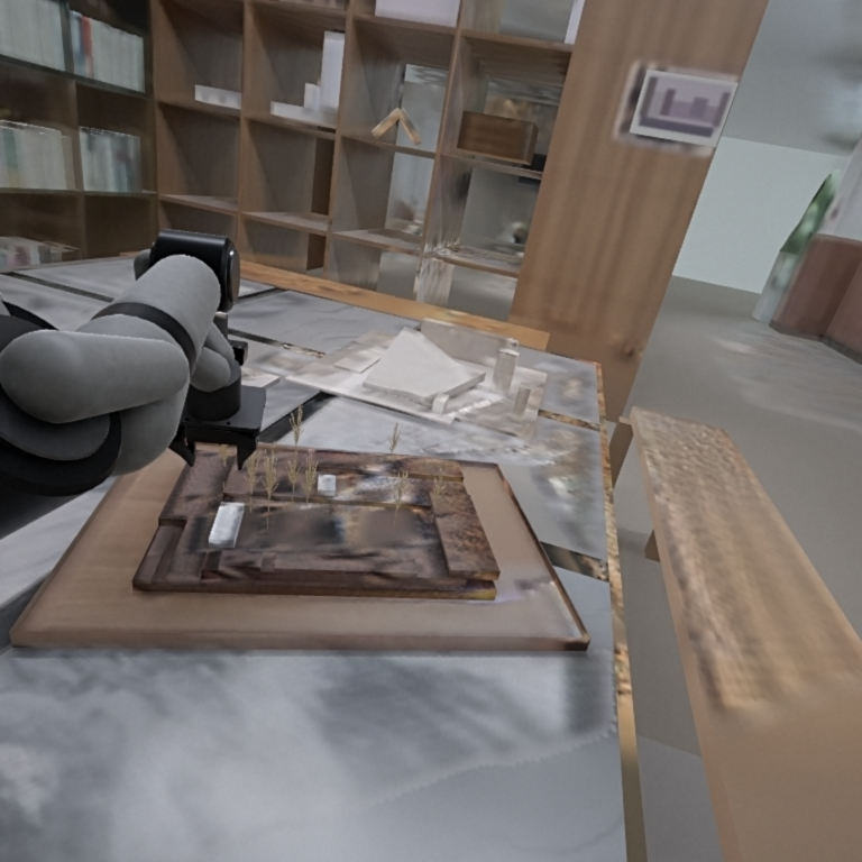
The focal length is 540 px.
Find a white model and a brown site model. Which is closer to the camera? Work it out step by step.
White model: pixel (441, 391), depth ~ 128.9 cm
Brown site model: pixel (401, 575), depth ~ 66.3 cm
Depths: 66.3 < 128.9
Answer: brown site model
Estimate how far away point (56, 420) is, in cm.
20.5
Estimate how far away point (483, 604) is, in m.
0.687
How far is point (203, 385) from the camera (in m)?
0.514
